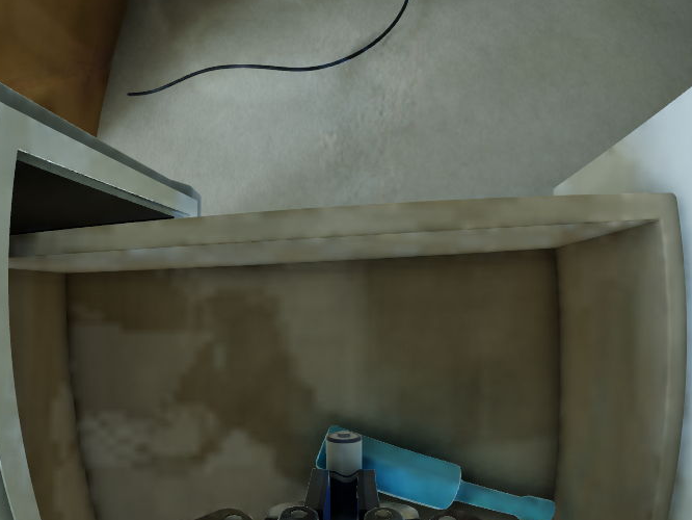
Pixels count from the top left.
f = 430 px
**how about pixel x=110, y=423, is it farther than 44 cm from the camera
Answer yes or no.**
No.

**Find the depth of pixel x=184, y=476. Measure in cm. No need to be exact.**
19 cm.

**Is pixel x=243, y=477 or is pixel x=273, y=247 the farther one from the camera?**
Pixel x=243, y=477.

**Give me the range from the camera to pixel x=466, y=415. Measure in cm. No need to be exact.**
18 cm.

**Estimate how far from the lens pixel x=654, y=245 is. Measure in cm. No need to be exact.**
10 cm.

